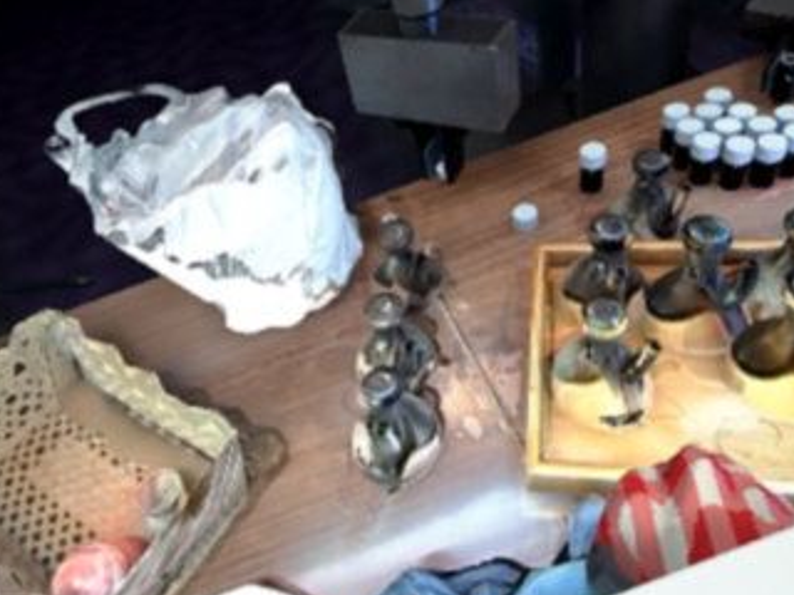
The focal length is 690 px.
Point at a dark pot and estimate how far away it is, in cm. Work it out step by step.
Location: (705, 296)
Endpoints: (670, 270), (746, 309)
Size in the image = sqrt((746 - 670)^2 + (309 - 270)^2) = 85 px
Physical size ≈ 7.1 cm
Distance = focal length * physical size / size in the image = 690 * 7.1 / 85 = 57.6 cm
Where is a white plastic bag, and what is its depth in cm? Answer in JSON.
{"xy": [276, 182], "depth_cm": 63.2}
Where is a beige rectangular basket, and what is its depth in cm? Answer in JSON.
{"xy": [68, 410], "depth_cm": 72.0}
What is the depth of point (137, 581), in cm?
51.6
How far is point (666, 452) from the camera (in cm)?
53.9
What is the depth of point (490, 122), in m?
0.605
